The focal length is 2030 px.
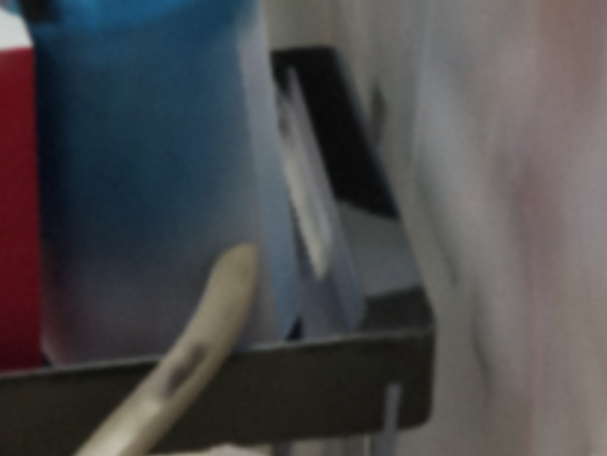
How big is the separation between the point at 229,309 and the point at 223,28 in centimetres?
8.8

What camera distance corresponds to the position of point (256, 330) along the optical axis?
2.281 ft

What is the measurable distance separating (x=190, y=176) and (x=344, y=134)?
0.123 m

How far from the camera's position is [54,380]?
2.151 ft

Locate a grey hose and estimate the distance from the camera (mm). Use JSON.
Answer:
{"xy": [235, 291], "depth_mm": 649}

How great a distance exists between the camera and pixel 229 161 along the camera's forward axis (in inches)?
25.70

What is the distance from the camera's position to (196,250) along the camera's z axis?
663 mm

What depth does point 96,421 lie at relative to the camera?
671mm

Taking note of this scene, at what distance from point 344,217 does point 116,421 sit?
6.39 inches

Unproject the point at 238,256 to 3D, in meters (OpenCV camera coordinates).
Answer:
(-0.021, 0.009, 0.666)

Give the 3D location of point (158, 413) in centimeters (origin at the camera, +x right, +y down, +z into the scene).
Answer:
(-4.2, 5.4, 59.2)

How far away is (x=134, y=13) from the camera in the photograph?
607 mm

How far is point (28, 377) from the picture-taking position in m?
0.653

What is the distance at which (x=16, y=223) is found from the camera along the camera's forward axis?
64.1 centimetres

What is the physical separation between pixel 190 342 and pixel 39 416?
0.241 ft
